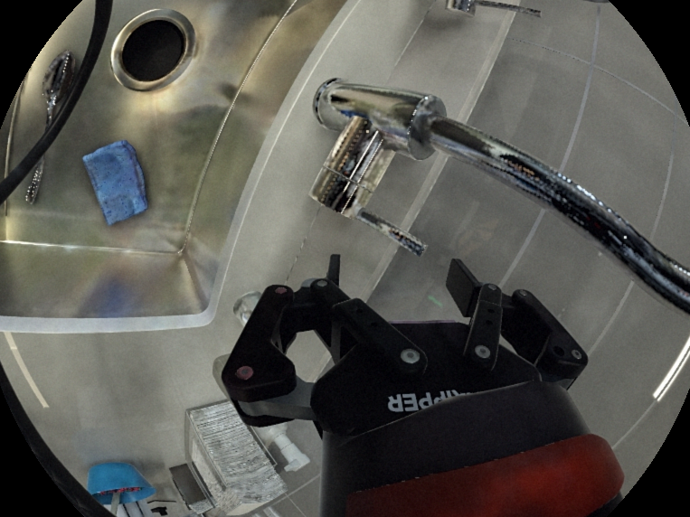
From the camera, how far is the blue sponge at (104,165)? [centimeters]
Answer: 19.4 cm
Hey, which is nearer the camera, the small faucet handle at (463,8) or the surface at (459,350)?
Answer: The surface at (459,350)
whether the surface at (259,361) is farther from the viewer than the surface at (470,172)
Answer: No
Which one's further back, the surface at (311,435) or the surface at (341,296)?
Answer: The surface at (311,435)
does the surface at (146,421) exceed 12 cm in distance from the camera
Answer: Yes
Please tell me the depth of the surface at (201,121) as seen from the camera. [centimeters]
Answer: 27.1 cm
